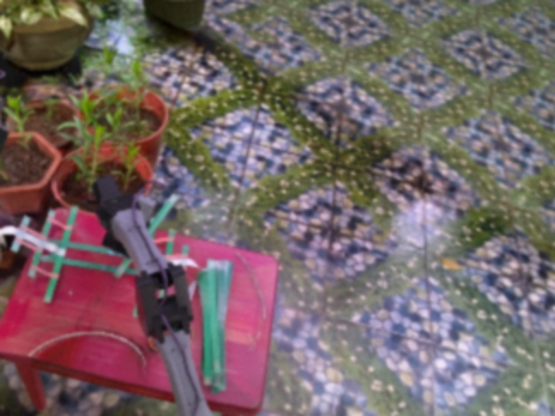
Does the large planter at (33, 14) lie beyond 400 cm of the camera? Write 1 for yes and 0 for no.
=> 0
Range to the green strip at (206, 370)? Answer in centimeters.
=> 115 cm, roughly.
For this image, is the camera closer to the spot at pixel (302, 387) or not, when compared with the spot at pixel (36, 118)? Write 1 for yes and 0 for no.
=> 1
Kindly provide the distance between the large planter at (33, 14) and the green strip at (206, 370). Answer in centimeters.
=> I get 160 cm.
how far away is the spot at pixel (396, 355) from the camera in this shot
Answer in centimeters.
=> Depth: 190 cm.
please estimate depth for the spot at pixel (158, 141)
Answer in centimeters.
=> Depth: 202 cm.
Depth estimate for the spot at pixel (220, 31), please. Answer in centimeters.
=> 292 cm or so.
Depth estimate for the spot at pixel (425, 214), please. Answer in centimeters.
=> Somewhere near 240 cm.
